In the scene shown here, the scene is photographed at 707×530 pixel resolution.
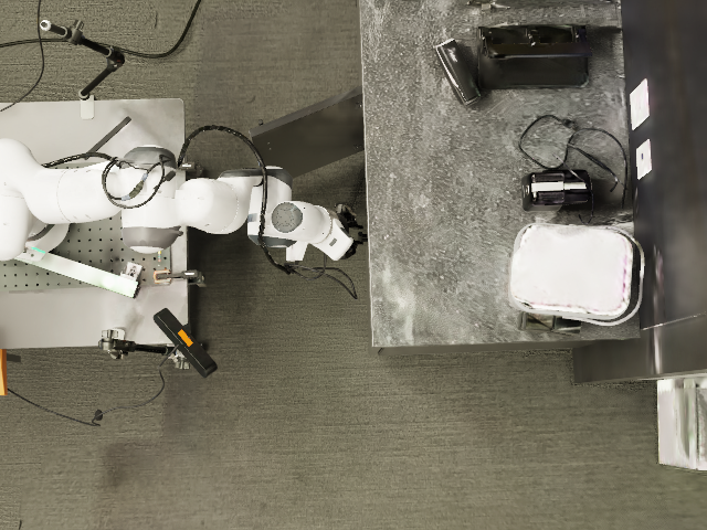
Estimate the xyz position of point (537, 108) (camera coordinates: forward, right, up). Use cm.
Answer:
(306.3, 43.4, 36.9)

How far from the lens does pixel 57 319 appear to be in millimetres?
3096

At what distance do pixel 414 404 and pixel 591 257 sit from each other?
1.199 metres

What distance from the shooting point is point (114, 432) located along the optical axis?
382.1 cm

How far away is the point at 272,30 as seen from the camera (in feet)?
13.002

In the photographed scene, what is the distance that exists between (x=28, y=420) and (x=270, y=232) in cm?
131.8

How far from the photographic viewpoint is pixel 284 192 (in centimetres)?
293.2

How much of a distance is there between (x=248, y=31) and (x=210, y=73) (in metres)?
0.173

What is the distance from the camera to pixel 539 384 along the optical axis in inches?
151.74

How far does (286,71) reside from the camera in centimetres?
395.0

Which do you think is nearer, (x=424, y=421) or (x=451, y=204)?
(x=451, y=204)

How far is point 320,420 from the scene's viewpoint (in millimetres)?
3834

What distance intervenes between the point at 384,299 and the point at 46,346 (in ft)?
2.672

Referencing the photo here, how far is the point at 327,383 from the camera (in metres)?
3.846

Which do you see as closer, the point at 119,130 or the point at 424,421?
the point at 119,130

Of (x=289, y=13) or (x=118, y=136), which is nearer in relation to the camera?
(x=118, y=136)

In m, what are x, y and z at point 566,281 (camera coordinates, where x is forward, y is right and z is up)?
(2.760, 0.452, -0.034)
